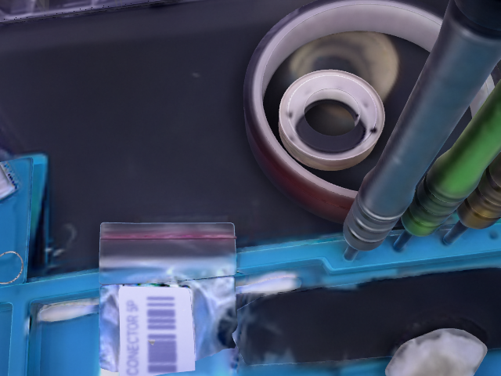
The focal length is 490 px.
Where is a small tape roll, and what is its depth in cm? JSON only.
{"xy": [373, 117], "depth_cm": 17.2}
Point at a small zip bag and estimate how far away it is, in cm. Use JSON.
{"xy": [187, 321], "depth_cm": 15.0}
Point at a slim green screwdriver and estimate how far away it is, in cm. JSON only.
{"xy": [450, 166], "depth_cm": 10.6}
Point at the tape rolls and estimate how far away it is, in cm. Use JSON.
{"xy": [279, 46], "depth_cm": 18.3}
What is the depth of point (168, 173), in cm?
17.9
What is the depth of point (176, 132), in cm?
18.6
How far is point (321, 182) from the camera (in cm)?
15.8
